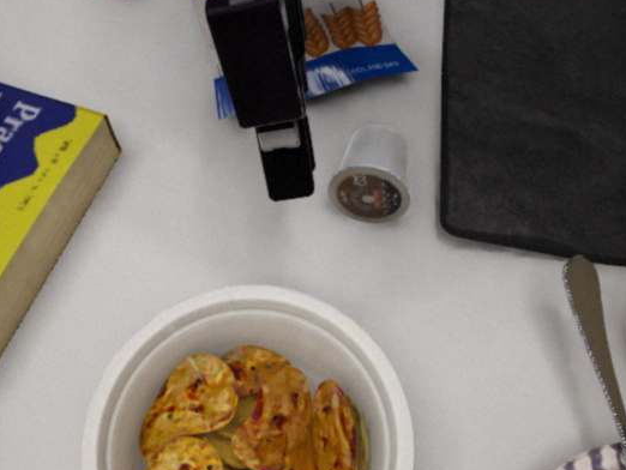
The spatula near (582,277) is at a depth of 0.385 metres.
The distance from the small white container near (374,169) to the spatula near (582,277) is 0.126 metres.
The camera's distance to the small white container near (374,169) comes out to 0.430 metres.
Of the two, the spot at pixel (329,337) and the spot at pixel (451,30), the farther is the spot at pixel (451,30).
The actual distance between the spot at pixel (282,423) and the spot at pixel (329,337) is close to 0.049 metres.
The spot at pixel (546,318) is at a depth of 0.438 metres.
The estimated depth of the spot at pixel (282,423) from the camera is 0.373 metres.
